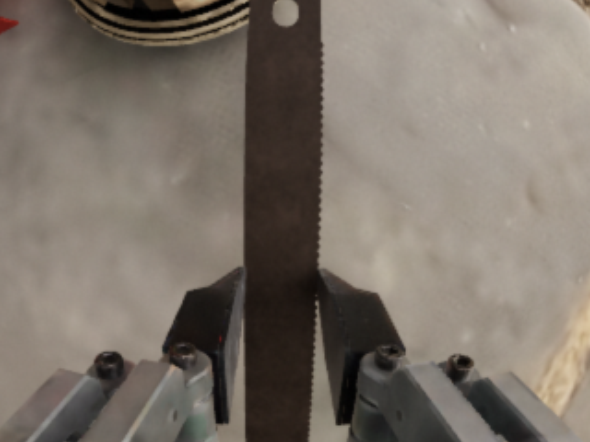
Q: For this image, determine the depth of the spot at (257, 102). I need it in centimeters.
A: 12.5
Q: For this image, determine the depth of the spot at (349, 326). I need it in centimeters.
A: 8.5
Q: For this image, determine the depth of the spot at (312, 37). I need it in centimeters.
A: 12.3
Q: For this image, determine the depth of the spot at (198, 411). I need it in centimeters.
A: 6.5
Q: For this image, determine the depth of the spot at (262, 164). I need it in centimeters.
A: 12.8
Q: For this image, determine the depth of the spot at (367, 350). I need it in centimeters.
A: 7.6
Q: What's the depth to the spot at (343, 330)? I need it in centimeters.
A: 8.3
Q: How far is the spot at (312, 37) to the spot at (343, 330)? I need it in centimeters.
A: 9.2
